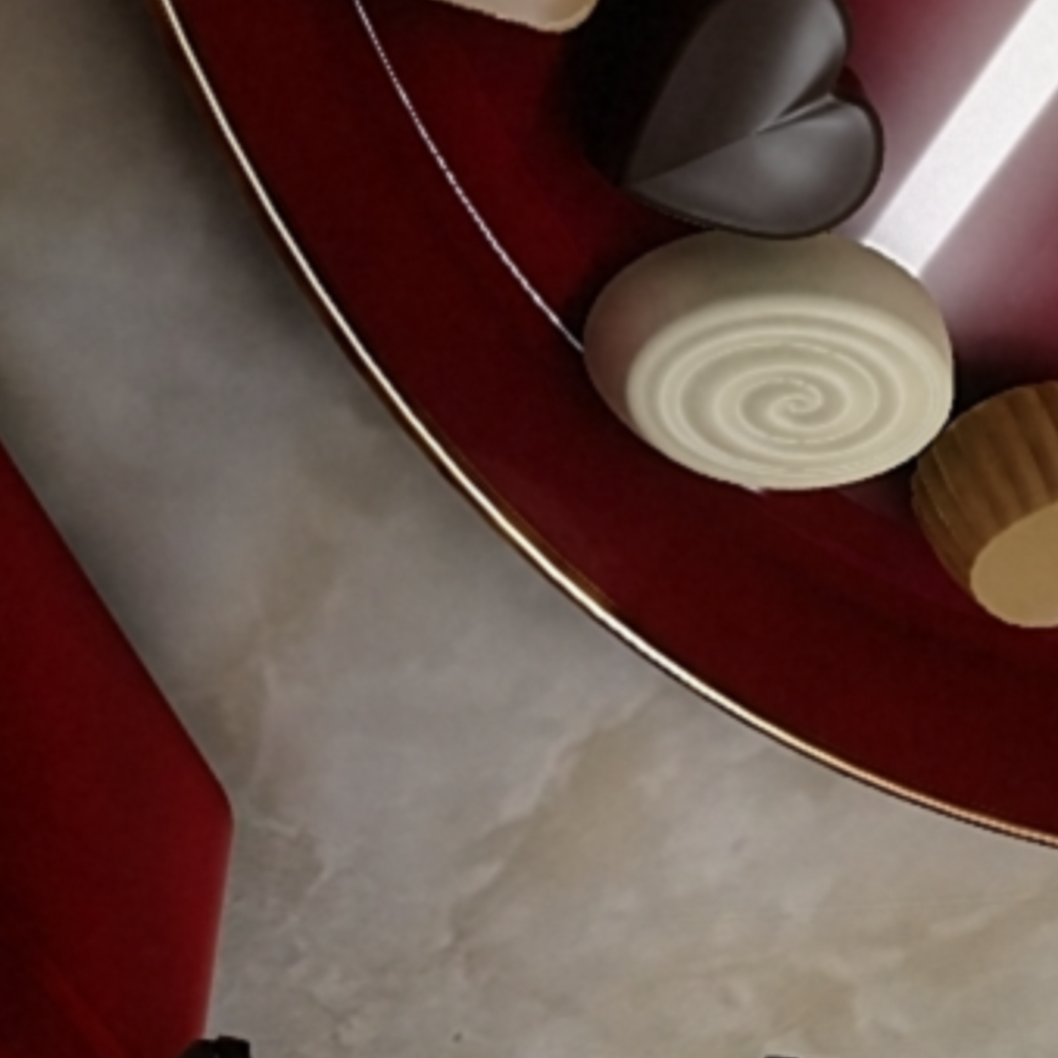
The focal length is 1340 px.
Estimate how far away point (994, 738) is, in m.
0.16
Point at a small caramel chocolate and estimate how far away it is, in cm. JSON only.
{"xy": [1009, 488], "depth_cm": 13.7}
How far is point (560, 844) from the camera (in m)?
0.19
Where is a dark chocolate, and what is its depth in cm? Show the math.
Position in the image: (681, 117)
Opposite edges: (602, 95), (867, 95)
Apparent size = 867 - 602 = 265 px
True size ~ 2.4 cm
Distance from the camera = focal length * true size / apparent size = 1340 * 2.4 / 265 = 12.1 cm
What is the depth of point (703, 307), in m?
0.13
